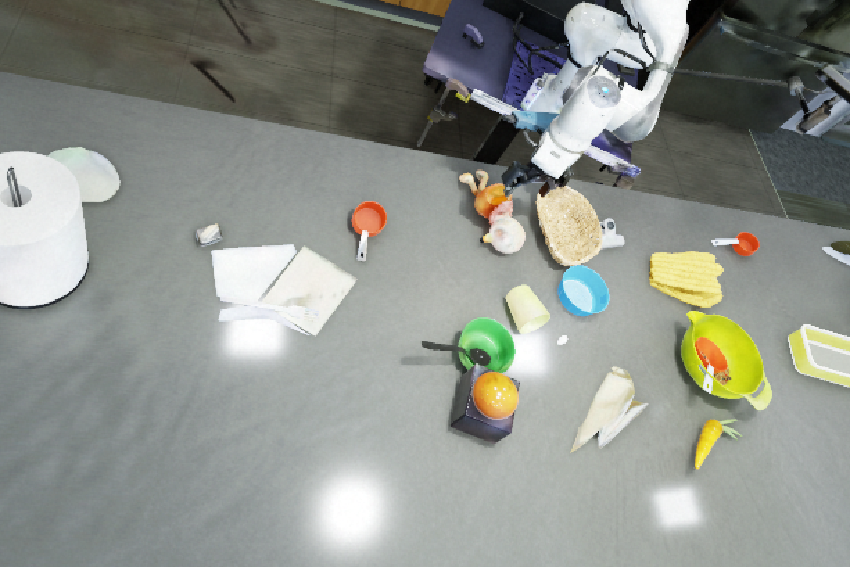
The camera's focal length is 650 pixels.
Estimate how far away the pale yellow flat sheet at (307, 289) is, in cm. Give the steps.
Actual size ≈ 12.3 cm
Edge pixels: (284, 272), (334, 309)
Apparent size = √((334 - 284)² + (309 - 272)²) = 62 px
Depth = focal length · actual size / apparent size = 650 · 12.3 / 62 = 129.0 cm
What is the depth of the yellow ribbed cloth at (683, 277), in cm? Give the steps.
Actual size ≈ 16.7 cm
Edge pixels: (650, 276), (718, 280)
Apparent size = √((718 - 650)² + (280 - 276)²) = 68 px
Depth = focal length · actual size / apparent size = 650 · 16.7 / 68 = 159.6 cm
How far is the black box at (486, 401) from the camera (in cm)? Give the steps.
Actual size ≈ 13.7 cm
Edge pixels: (478, 438), (494, 370)
Apparent size = √((494 - 478)² + (438 - 370)²) = 70 px
Depth = focal length · actual size / apparent size = 650 · 13.7 / 70 = 127.2 cm
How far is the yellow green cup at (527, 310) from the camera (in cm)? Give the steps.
Actual size ≈ 10.5 cm
Edge pixels: (516, 287), (537, 328)
Apparent size = √((537 - 516)² + (328 - 287)²) = 46 px
Depth = focal length · actual size / apparent size = 650 · 10.5 / 46 = 148.4 cm
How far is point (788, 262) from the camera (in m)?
1.847
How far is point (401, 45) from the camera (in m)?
3.206
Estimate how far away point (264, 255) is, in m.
1.286
